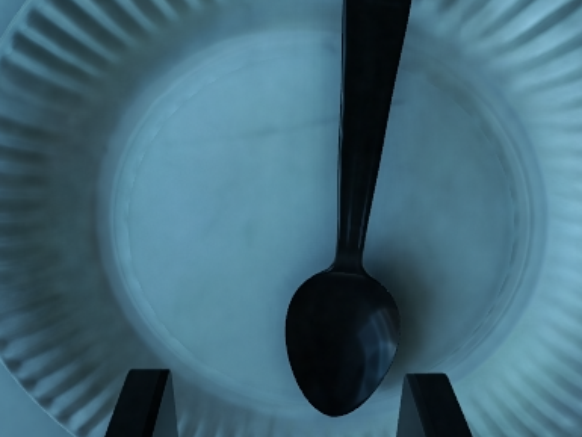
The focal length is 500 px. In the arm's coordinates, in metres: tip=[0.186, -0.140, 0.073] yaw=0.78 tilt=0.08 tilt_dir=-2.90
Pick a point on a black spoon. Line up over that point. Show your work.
Black spoon: at (354, 322)
Where the gripper would land: (297, 212)
Offset right in the picture ≈ 0.021 m
Offset up in the picture ≈ -0.040 m
Picture right, in the arm's axes = (cos(yaw), sin(yaw)) = (cos(0.78), sin(0.78)) = (0.711, 0.703)
Picture up, in the arm's axes = (-sin(yaw), cos(yaw)) = (-0.703, 0.711)
Move = offset right × picture right + offset up × picture up = 0.021 × (0.711, 0.703) + (-0.040) × (-0.703, 0.711) = (0.043, -0.014) m
Target = tip + move = (0.186, -0.140) + (0.043, -0.014) = (0.229, -0.154) m
Distance to move = √(0.043² + (-0.014)²) = 0.045 m
Lined up already (within 0.02 m)? 0.045 ≥ 0.02, so no
